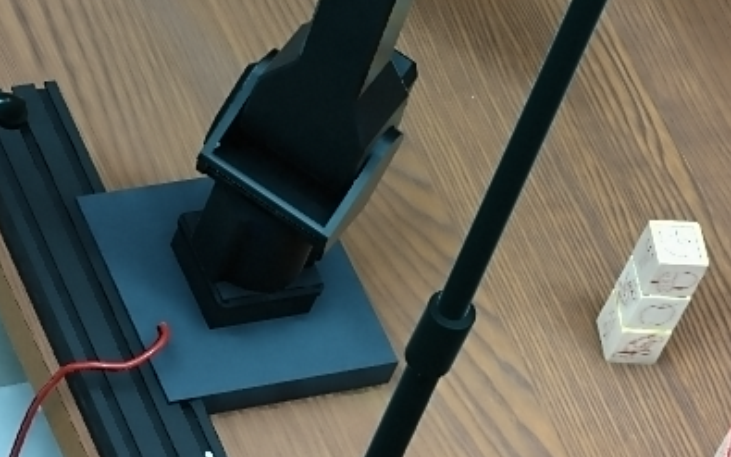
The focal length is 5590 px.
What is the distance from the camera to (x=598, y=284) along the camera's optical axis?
3157mm

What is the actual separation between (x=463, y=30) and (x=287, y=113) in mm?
327

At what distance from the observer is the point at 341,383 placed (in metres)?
3.044

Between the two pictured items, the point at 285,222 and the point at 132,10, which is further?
the point at 132,10

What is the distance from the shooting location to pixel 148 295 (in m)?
3.026

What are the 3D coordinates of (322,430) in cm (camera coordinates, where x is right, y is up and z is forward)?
(-2.3, -10.9, 303.4)

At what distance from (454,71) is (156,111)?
19.1 cm

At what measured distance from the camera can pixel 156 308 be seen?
302.2 cm

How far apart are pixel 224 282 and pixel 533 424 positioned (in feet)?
0.651

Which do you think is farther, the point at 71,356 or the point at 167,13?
the point at 167,13

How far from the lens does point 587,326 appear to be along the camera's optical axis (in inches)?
123.44

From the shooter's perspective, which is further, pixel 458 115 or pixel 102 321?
pixel 458 115

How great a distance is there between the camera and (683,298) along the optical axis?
308.7 centimetres

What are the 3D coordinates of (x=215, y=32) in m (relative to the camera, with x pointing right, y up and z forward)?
(-0.085, 0.112, 3.190)

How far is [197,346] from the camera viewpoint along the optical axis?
3.014m

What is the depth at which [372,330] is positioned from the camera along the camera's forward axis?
305.7 centimetres

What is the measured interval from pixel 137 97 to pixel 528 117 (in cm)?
64.3
